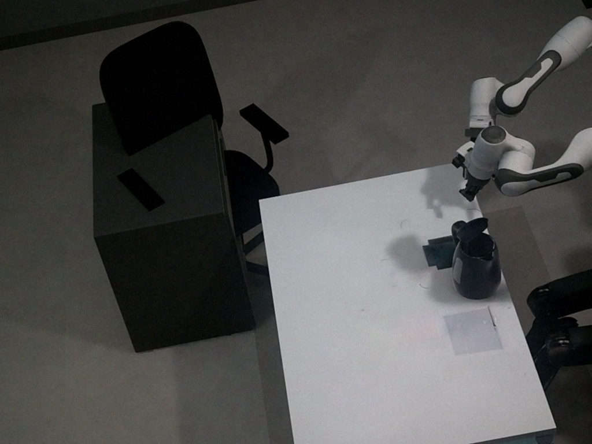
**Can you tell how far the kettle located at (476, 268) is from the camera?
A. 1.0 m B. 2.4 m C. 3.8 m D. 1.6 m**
C

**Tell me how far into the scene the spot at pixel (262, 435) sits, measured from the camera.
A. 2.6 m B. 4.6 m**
B

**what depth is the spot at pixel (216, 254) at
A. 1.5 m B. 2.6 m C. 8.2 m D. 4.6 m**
D

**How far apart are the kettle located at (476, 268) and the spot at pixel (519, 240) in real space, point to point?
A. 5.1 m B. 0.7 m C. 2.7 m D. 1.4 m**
D

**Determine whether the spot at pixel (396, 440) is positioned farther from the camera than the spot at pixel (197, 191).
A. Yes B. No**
B

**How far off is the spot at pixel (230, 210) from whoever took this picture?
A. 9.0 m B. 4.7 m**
B

